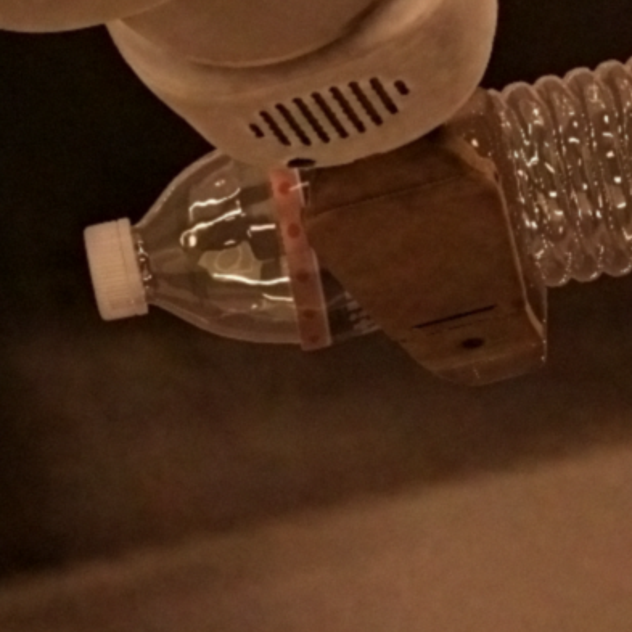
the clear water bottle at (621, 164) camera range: 0.831 meters.
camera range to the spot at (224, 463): 0.855 meters.
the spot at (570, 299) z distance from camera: 0.876 meters.
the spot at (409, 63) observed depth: 0.609 meters.
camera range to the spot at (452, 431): 0.854 meters.
